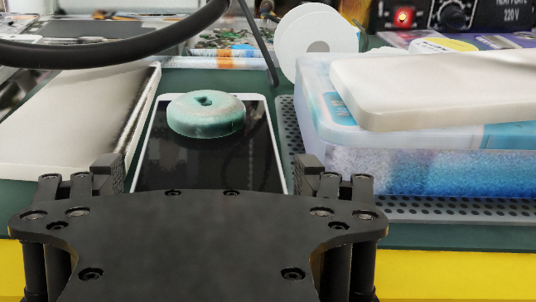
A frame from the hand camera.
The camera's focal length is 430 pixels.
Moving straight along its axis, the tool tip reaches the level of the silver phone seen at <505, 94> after 1.8 cm.
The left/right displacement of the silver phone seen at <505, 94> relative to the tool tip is 12.7 cm right.
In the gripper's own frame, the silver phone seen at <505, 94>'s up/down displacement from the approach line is 3.1 cm up.
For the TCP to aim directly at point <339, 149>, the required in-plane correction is 5.4 cm right and 0.9 cm up.
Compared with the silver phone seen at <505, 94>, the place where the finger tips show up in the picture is lower.
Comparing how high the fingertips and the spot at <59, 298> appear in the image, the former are higher.
